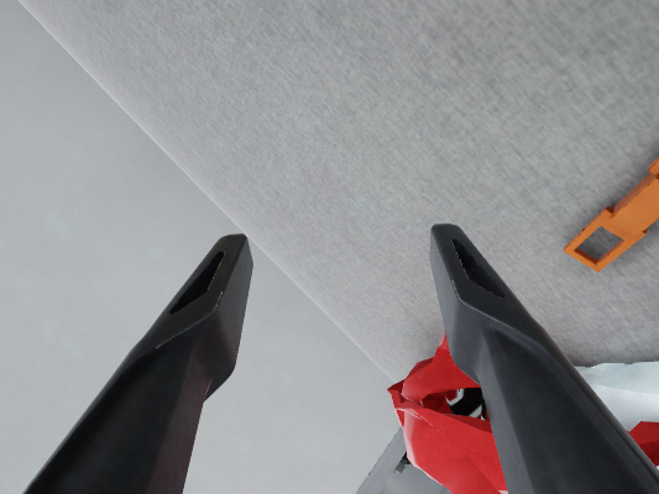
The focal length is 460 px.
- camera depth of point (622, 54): 0.13 m
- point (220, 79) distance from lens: 0.25 m
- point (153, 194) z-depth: 0.63 m
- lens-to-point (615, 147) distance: 0.14 m
